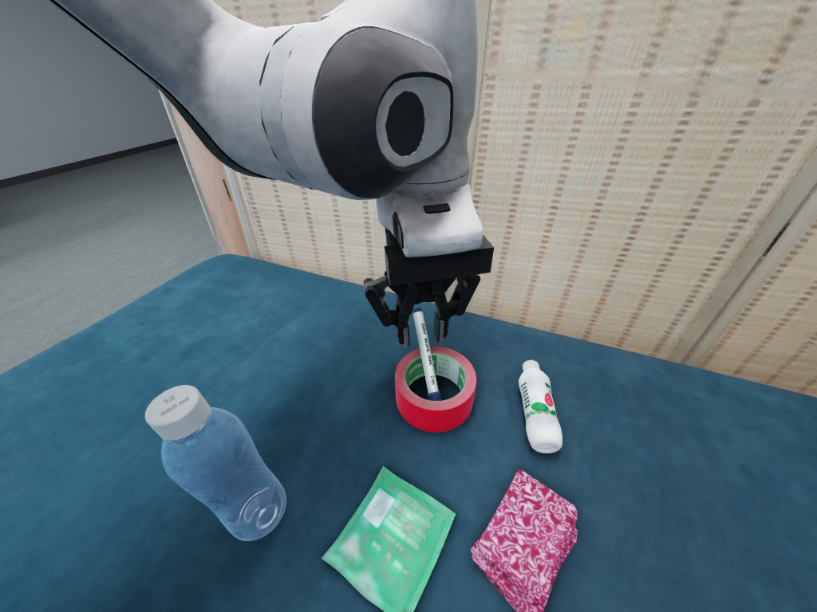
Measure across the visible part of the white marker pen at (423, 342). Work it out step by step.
Actual size ≈ 11.0 cm
Endpoints: (416, 308), (433, 392)
Size in the image = √((433 - 416)² + (392 - 308)²) = 86 px
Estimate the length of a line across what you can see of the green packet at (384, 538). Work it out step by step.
Actual size ≈ 8.7 cm
Endpoints: (351, 516), (432, 570)
Size in the image = √((432 - 351)² + (570 - 516)²) = 97 px
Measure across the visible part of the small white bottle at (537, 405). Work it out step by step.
Actual size ≈ 10.1 cm
Endpoints: (529, 368), (549, 453)
Size in the image = √((549 - 529)² + (453 - 368)²) = 87 px
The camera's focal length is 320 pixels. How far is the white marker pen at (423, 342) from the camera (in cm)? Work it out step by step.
Depth = focal length · actual size / size in the image = 320 · 11.0 / 86 = 40.9 cm
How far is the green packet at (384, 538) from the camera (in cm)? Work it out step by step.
Depth = focal length · actual size / size in the image = 320 · 8.7 / 97 = 28.7 cm
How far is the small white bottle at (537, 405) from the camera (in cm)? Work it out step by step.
Depth = focal length · actual size / size in the image = 320 · 10.1 / 87 = 37.1 cm
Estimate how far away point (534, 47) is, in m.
0.417
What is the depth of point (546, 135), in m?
0.469
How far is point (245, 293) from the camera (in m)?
0.629
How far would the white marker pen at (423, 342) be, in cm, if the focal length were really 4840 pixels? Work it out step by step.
Depth = focal length · actual size / size in the image = 4840 · 11.0 / 86 = 619.1 cm
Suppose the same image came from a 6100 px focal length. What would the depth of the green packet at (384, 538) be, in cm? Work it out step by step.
Depth = focal length · actual size / size in the image = 6100 · 8.7 / 97 = 547.1 cm
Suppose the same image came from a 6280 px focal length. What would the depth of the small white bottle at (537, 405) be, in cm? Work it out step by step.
Depth = focal length · actual size / size in the image = 6280 · 10.1 / 87 = 729.1 cm
